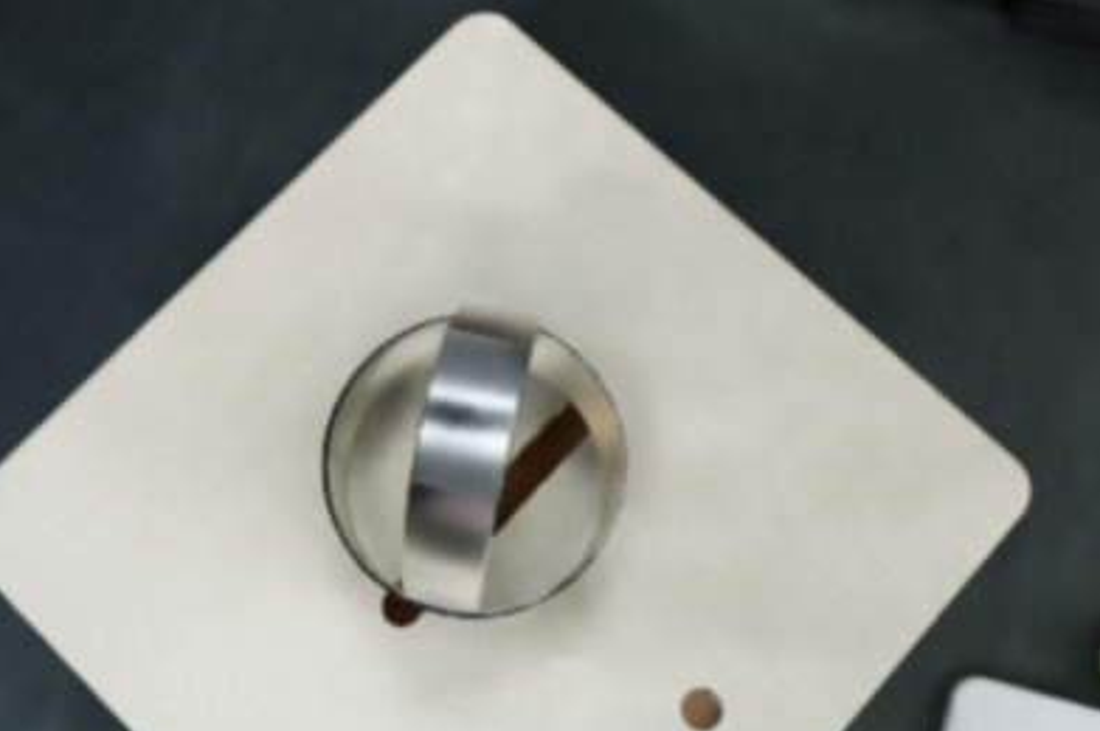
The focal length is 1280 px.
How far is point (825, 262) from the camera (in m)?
0.37
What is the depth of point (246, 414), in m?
0.25
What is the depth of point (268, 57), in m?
0.38
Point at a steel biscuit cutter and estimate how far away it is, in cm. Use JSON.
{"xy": [465, 470], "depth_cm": 16.2}
